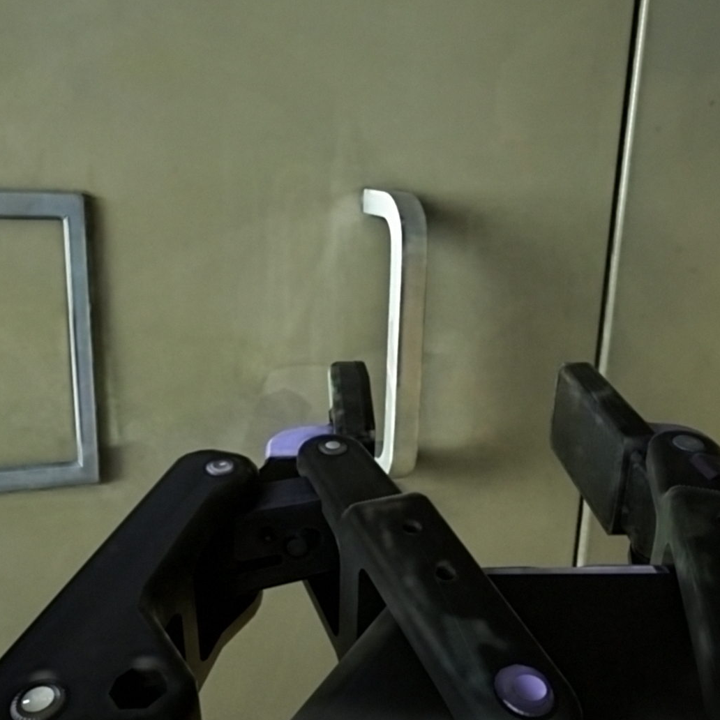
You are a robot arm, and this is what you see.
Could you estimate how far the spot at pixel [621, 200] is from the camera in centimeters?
27.8 centimetres
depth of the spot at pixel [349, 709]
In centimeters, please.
7.7 centimetres
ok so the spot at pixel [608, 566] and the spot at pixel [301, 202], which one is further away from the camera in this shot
the spot at pixel [301, 202]
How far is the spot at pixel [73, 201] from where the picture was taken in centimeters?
21.2 centimetres
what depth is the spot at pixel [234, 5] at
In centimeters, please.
21.8 centimetres
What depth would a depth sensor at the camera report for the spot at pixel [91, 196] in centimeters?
21.6 centimetres
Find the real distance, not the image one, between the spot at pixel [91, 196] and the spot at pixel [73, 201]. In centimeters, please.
0.6 centimetres
